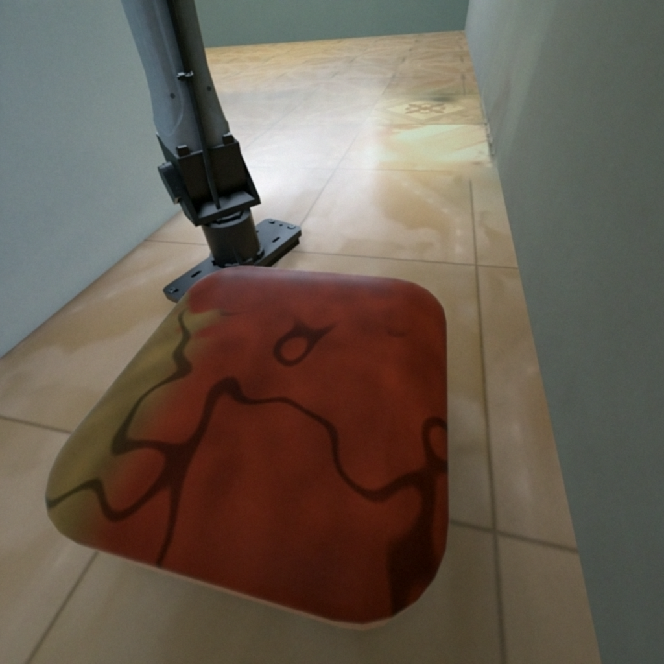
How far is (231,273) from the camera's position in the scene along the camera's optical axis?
0.277 m

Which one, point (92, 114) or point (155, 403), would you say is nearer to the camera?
point (155, 403)

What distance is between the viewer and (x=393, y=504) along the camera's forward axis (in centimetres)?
14.6

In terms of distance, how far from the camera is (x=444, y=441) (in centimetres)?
17.3

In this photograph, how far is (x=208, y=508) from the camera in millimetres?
150

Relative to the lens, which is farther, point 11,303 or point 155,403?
point 11,303

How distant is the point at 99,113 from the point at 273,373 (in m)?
0.451

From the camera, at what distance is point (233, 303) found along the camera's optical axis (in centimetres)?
24.7

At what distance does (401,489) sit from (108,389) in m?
0.186

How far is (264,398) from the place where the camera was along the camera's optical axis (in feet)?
0.613

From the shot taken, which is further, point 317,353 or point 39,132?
point 39,132

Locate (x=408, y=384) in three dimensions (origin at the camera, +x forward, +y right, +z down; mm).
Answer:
(189, 44, 30)

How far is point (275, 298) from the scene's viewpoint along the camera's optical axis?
247 millimetres

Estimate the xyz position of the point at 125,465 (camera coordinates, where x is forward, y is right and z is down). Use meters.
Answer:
(0.166, -0.104, 0.067)

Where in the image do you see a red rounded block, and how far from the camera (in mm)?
(336, 428), 171 mm

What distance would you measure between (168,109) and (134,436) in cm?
28.3

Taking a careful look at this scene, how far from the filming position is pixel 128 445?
0.567ft

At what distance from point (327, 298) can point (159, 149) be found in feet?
1.529
